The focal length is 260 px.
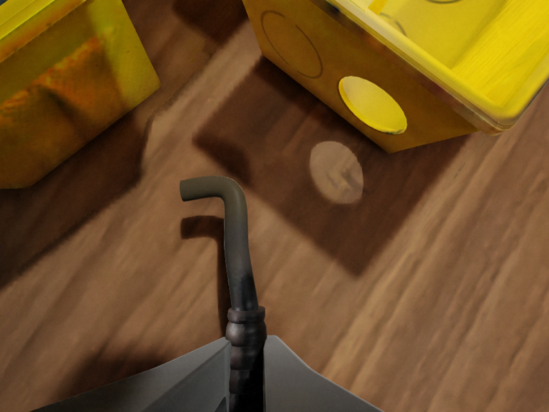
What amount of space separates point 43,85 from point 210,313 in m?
0.07

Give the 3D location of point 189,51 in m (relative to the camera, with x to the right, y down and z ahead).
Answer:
(-0.031, -0.056, 0.095)

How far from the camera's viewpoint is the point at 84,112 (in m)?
0.08

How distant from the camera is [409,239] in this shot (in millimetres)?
87

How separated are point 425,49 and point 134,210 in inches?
4.58

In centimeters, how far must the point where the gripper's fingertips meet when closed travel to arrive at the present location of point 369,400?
4.3

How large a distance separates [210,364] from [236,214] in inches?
1.39

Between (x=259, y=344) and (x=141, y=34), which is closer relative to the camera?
(x=259, y=344)

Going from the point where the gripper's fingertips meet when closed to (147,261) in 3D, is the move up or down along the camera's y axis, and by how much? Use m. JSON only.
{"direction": "up", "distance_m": 0.023}

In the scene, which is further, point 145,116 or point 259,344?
point 145,116

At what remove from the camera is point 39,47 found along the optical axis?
0.05 metres

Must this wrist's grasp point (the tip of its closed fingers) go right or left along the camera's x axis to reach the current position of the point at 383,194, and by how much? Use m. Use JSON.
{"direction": "right", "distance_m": 0.044}

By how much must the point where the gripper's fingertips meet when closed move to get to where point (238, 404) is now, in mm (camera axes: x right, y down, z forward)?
(-2, 3, -12)

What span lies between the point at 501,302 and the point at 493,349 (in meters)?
0.01

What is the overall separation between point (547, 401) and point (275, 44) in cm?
14.2

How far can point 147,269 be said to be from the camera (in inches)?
3.42

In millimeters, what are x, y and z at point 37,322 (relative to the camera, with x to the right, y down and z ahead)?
(-77, 38, 85)

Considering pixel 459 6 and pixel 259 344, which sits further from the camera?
pixel 459 6

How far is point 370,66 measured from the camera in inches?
2.21

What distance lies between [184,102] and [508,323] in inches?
5.24

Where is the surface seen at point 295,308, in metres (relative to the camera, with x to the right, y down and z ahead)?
(0.007, 0.034, 0.085)

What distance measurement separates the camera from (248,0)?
0.226ft

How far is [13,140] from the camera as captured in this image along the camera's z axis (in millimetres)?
68

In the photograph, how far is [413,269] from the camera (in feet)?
0.28

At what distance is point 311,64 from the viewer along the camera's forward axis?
74 millimetres
